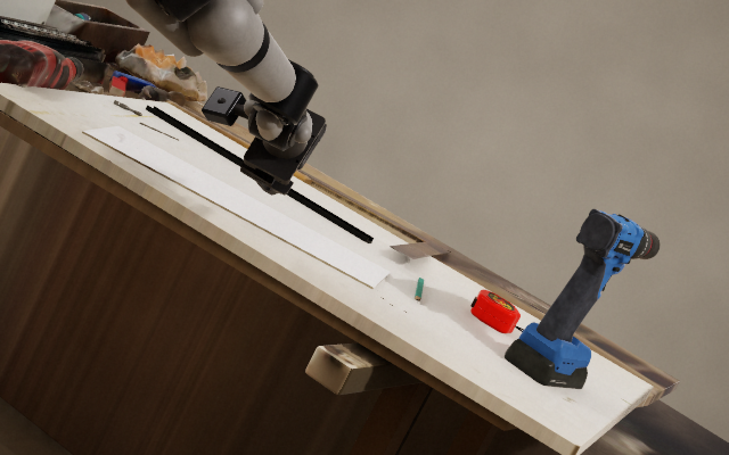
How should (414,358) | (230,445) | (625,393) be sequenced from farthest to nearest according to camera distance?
(230,445) > (625,393) > (414,358)

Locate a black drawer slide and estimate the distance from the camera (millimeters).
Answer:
[181, 129], 2257 millimeters

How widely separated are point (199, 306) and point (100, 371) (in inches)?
10.84

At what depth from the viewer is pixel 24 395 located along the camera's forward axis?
9.712 feet

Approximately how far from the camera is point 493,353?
186.9cm

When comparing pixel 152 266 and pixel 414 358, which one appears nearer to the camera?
pixel 414 358

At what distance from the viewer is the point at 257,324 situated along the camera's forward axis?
2.706 m

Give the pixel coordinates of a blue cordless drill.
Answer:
[627,238]

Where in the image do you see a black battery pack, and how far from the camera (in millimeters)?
(524, 354), 1848 millimeters

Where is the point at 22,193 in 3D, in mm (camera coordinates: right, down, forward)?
(-725, -71, 2983)

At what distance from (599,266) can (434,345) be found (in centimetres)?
24.6

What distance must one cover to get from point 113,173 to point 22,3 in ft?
2.184

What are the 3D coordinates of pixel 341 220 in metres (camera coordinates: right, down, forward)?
(-0.036, -0.011, 2.171)

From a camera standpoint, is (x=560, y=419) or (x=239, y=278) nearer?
(x=560, y=419)

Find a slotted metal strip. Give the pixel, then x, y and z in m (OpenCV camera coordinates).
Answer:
[74, 39], at (-0.495, -0.322, 2.403)

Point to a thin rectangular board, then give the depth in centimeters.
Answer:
[324,248], 195.4 centimeters

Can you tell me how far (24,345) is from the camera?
2.965 meters

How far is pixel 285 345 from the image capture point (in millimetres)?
2677

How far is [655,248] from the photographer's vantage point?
189.7 centimetres

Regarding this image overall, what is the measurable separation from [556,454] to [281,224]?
750 mm

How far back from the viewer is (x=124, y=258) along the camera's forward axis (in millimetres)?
2855

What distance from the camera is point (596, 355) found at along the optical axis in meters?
2.160
